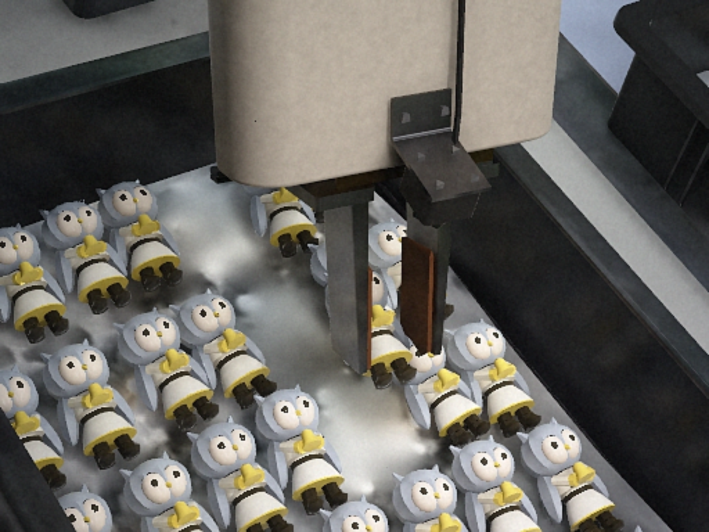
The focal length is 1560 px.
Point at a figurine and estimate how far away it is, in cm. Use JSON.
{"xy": [164, 371], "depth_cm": 69.7}
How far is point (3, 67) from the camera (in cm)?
95.5
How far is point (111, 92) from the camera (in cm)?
72.5
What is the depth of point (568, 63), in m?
1.089
